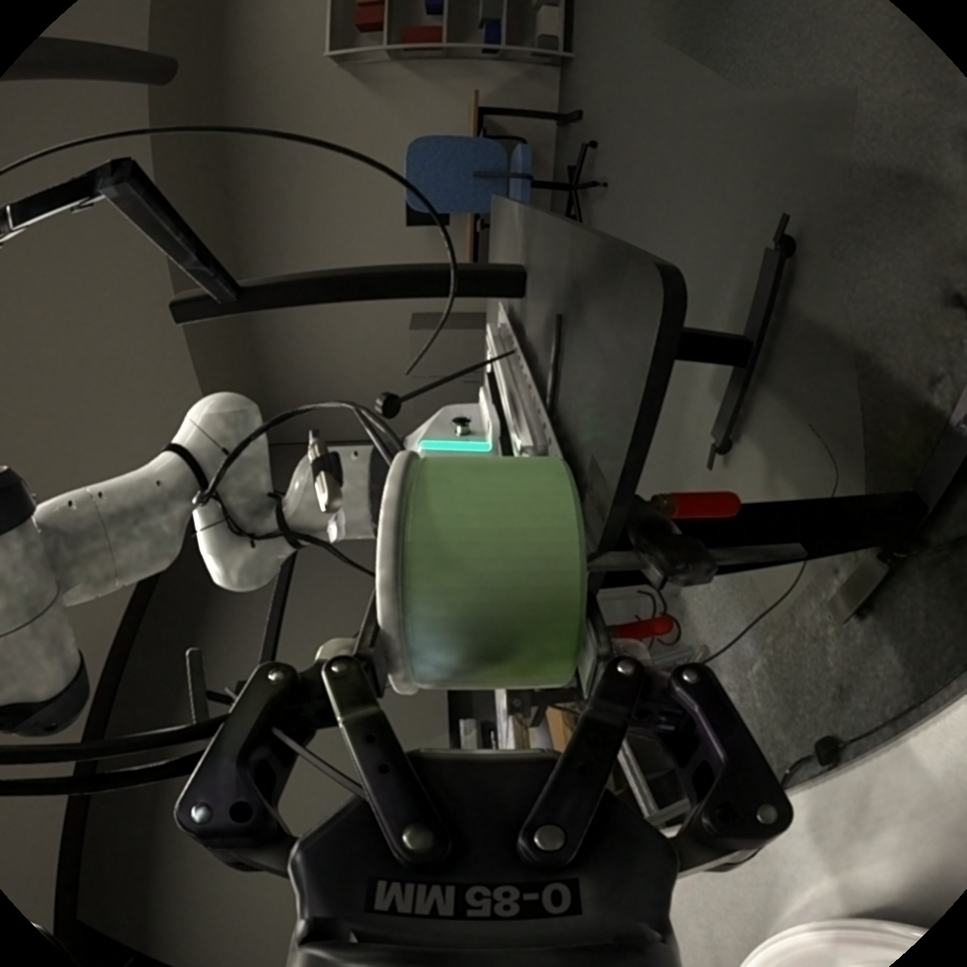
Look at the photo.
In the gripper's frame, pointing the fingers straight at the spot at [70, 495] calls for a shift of 39.2 centimeters to the left and 1.7 centimeters down.
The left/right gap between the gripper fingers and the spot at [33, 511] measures 33.1 centimeters to the left.
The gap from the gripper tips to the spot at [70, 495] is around 41.1 centimeters.
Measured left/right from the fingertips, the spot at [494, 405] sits 1.3 centimeters to the right.
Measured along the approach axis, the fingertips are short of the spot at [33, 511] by 3.9 centimeters.
